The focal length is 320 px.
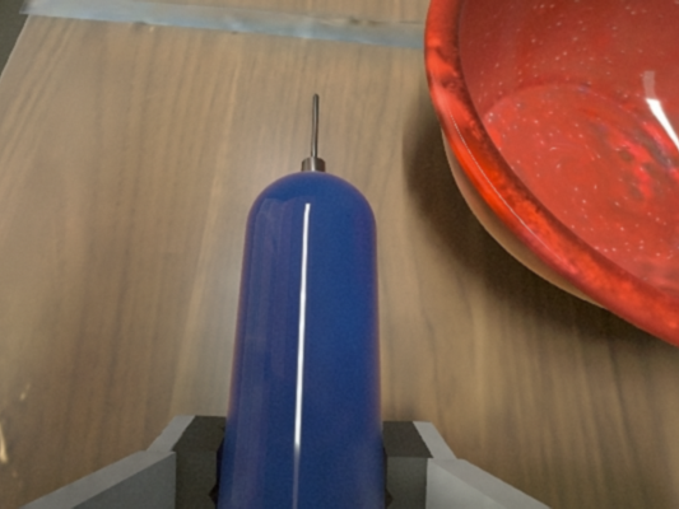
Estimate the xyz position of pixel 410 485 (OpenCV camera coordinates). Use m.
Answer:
(0.014, 0.048, 0.068)

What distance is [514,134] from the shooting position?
14.8 centimetres

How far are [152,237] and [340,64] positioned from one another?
0.118 m

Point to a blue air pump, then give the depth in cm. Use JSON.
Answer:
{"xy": [284, 440], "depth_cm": 5.8}

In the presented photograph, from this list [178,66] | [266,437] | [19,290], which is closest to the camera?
[266,437]

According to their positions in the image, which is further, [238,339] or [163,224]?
[163,224]

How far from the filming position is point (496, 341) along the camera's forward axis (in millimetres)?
122

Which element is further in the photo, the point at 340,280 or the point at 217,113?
the point at 217,113

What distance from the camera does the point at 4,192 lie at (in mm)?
121

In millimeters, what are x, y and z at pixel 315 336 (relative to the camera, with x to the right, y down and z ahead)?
(-5, 16, 64)

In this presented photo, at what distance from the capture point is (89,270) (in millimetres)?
115

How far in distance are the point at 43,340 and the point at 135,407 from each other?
0.043m

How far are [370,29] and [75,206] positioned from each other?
0.523 ft

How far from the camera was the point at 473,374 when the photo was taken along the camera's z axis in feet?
0.387

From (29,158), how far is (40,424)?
0.107 metres

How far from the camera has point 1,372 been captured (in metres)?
0.102

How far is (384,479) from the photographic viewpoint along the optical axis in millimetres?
69

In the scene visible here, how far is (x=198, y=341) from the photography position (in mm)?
112
